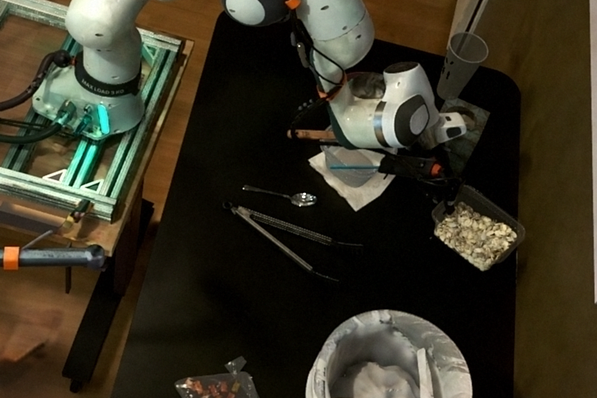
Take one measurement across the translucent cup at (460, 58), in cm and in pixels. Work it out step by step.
Real size: about 17.9 cm
Edge pixels: (436, 91), (477, 35)
Size in the image = sqrt((477 - 436)^2 + (91 - 35)^2) = 69 px
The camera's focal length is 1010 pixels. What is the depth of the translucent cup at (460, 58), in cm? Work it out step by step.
Depth = focal length * real size / size in the image = 1010 * 17.9 / 69 = 262.0 cm
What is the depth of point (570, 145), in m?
2.139
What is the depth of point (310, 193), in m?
2.286
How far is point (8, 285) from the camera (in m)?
2.725
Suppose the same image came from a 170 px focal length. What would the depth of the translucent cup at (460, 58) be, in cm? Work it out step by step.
Depth = focal length * real size / size in the image = 170 * 17.9 / 69 = 44.1 cm
